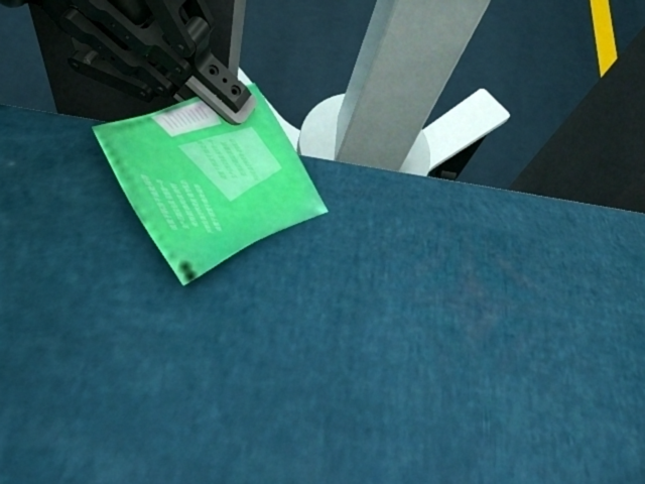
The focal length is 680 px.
Operator: Give the 3D distance separating the green flat sachet seen at (216,167) and the spot at (41,41).
Robot: 224 millimetres
Operator: Which is nearer in depth, the spot at (339,106) or the green flat sachet seen at (216,167)?
Robot: the green flat sachet seen at (216,167)
Operator: Depth of the spot at (261,457) from the viewer?
Robot: 320 millimetres
Operator: How far is the spot at (77,179) from where the picture was taken?
Robot: 365 millimetres
Operator: Could you estimate how far the spot at (38,153) is from the camera?
Robot: 368 millimetres
Operator: distance camera the spot at (582,466)
Robot: 347 millimetres
Operator: By how much does the camera's distance to the spot at (41,41) exceed its distance to the spot at (358,411)?
Robot: 161 millimetres
